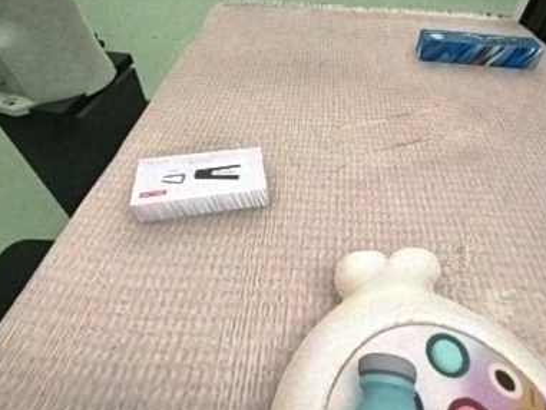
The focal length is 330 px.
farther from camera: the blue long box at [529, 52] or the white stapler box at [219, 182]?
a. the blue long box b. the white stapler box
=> a. the blue long box
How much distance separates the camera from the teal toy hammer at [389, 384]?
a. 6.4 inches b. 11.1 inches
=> a. 6.4 inches
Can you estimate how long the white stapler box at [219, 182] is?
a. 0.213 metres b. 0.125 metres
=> b. 0.125 metres
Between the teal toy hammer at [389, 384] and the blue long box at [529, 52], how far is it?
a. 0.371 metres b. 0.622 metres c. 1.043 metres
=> b. 0.622 metres
